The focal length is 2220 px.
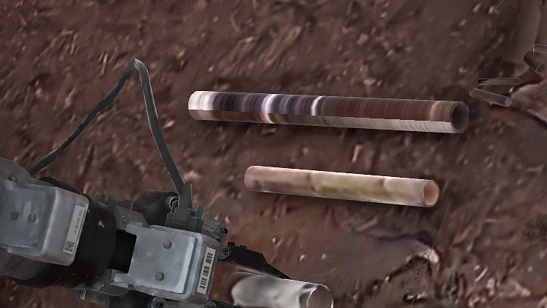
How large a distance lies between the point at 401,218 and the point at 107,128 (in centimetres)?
33.0

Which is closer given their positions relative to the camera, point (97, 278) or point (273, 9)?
point (97, 278)

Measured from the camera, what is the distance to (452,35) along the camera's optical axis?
156.6cm

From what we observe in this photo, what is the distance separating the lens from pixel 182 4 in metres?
1.769

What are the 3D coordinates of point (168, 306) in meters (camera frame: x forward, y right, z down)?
(1.408, -0.066, 0.096)

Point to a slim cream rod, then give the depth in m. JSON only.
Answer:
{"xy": [360, 189], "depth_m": 1.523}

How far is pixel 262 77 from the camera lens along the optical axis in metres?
1.668

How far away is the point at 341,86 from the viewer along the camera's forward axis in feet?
5.283

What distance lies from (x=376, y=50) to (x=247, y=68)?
122 mm

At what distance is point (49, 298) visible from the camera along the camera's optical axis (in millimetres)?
1693

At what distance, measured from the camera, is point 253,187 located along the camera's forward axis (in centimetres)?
159.7

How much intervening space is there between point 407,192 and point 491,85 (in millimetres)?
97

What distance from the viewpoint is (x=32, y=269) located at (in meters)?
1.349

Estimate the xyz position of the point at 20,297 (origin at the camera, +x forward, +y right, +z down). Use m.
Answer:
(1.715, -0.196, 0.111)

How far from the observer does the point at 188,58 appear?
173.2 cm

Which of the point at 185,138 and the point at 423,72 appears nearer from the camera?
the point at 423,72

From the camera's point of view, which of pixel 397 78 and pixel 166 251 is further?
pixel 397 78

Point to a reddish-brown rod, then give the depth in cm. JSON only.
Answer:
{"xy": [446, 120], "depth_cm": 150.1}

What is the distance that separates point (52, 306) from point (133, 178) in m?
0.116
